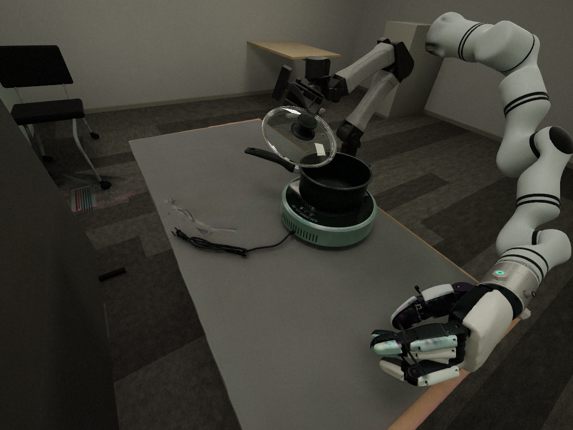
Which sits in front relative to the camera, the induction stove at [321, 234] or the spot at pixel [491, 404]?
Answer:
the induction stove at [321, 234]
For this image, is the office chair at [104, 186] less than 100 centimeters away from the camera?
Answer:
no
Given 38 centimeters, is the clear glass pot lid at [304, 138] nearer the camera than that?
Answer:
no
Checking: how far is the spot at pixel [411, 208] from my camera right now in centimeters?
Answer:
211.6 centimeters
From the camera, how far is the dark soup pot at [332, 191] in centimeters?
Answer:
60.6 centimeters
How far away does the spot at pixel [37, 330] sit from the point where this was shot in centimeters?
Answer:
67.6 centimeters
From the camera, how far is the spot at pixel [91, 351] in centimeters?
Answer:
96.4 centimeters
